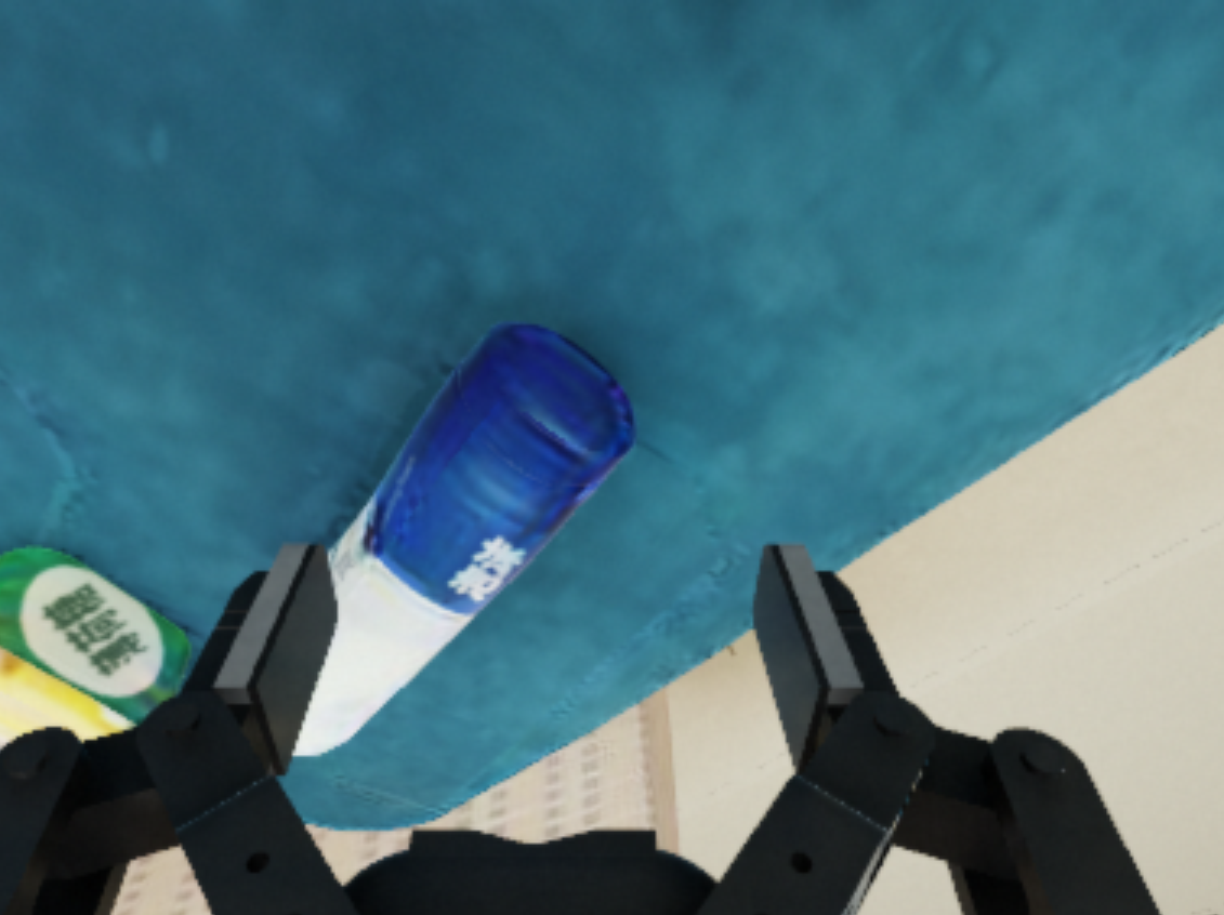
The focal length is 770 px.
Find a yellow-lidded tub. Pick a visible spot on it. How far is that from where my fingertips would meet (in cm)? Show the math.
Where the fingertips would meet: pixel (545, 559), depth ≈ 15.7 cm
Yellow-lidded tub: pixel (34, 621), depth ≈ 25.0 cm
Forward = object depth − fingertip depth = 25.0 − 15.7 = 9.3 cm
Right of the fingertips ≈ -16.9 cm
Down from the fingertips ≈ 3.2 cm
Straight-line distance = √(forward² + right² + down²) = √(9.3² + (-16.9)² + 3.2²) = 19.6 cm
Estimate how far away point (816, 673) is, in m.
0.118
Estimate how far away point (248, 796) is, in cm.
9.4
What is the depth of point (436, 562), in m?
0.207
